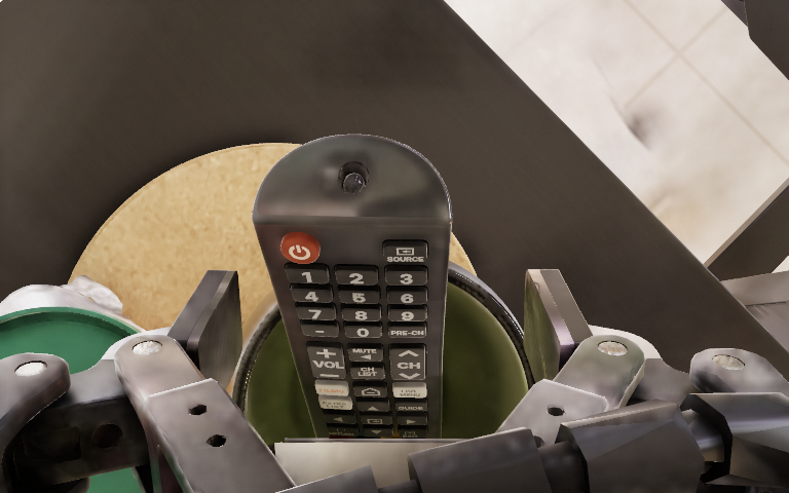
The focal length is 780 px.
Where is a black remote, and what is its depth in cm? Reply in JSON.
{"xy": [384, 273], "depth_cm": 18.5}
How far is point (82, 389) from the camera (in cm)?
13.9
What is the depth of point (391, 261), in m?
0.18
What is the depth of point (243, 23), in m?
0.35
